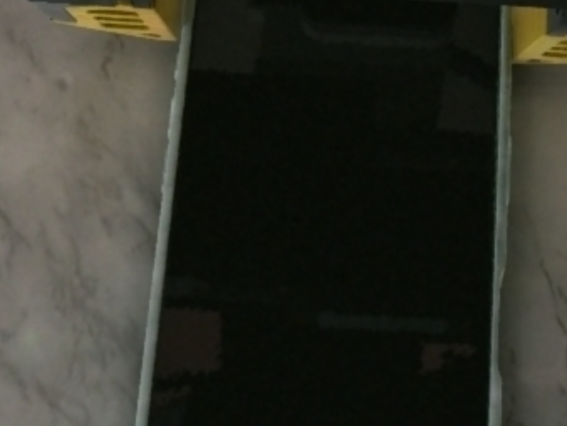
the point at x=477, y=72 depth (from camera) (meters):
0.50
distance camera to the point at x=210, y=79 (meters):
0.49
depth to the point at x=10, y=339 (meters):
0.47
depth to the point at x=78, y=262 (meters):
0.48
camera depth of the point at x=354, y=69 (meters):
0.50
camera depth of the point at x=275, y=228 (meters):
0.48
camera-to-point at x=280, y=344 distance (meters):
0.46
